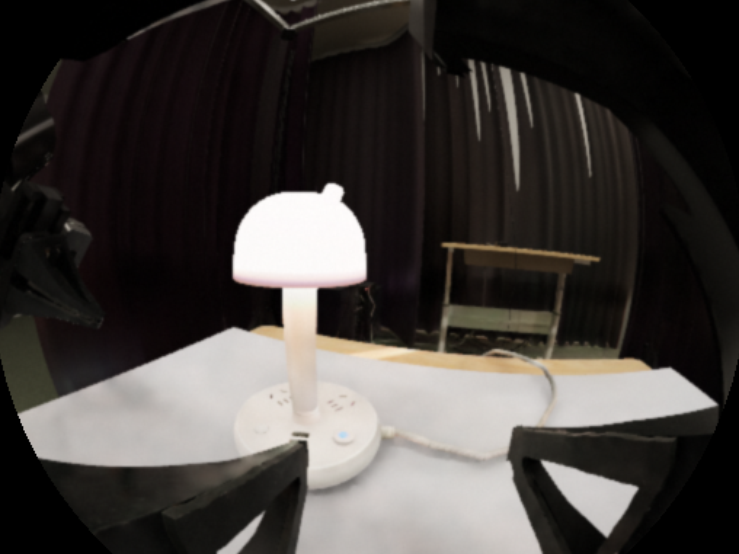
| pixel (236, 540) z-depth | 81 millimeters. |
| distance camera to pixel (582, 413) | 189 millimeters. |
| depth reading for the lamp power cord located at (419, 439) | 170 millimeters. |
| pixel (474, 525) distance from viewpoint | 101 millimeters. |
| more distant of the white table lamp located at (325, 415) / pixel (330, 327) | Pixel (330, 327). |
